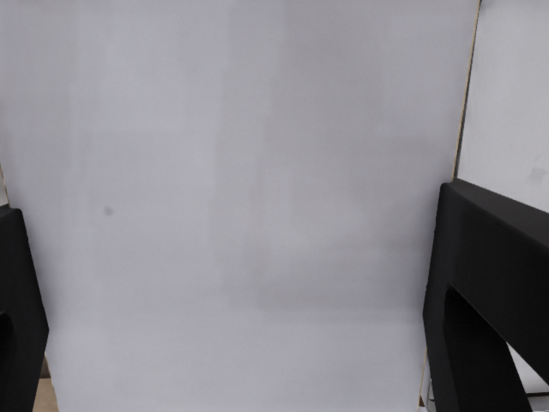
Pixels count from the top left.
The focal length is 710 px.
Operator: the depth at the spot at pixel (335,335)? Answer in a sentence.
Robot: The camera depth at the spot at pixel (335,335) is 9.0 centimetres.
Operator: In this image, is the spot at pixel (457,215) over 11 centimetres away from the camera? Write 1 for yes and 0 for no.
Robot: 0
Operator: What's the distance from my viewpoint to the spot at pixel (17,193)? Answer in a sentence.
Robot: The spot at pixel (17,193) is at a depth of 7.9 centimetres.
Operator: How far from the camera would you say the spot at pixel (193,151) is? Answer in a sentence.
Robot: The estimated depth of the spot at pixel (193,151) from the camera is 7.6 centimetres.
Operator: How far off is the spot at pixel (371,246) from whoever took this picture? Answer in a sentence.
Robot: Judging by eye, the spot at pixel (371,246) is 8.3 centimetres from the camera.
Operator: Looking at this photo, what's the depth of the spot at pixel (412,269)? Answer in a sentence.
Robot: In this image, the depth of the spot at pixel (412,269) is roughly 8.5 centimetres.
